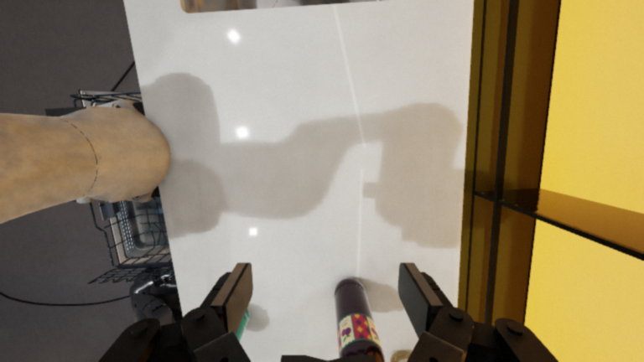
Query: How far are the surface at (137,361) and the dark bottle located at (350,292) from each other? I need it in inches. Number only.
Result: 15.6
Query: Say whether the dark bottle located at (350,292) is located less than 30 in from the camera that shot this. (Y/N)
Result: Y
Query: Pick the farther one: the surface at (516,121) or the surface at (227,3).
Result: surface at (227,3)
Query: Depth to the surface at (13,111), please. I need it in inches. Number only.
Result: 48.8
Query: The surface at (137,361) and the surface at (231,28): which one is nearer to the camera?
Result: surface at (137,361)
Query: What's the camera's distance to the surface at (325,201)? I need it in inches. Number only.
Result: 17.9
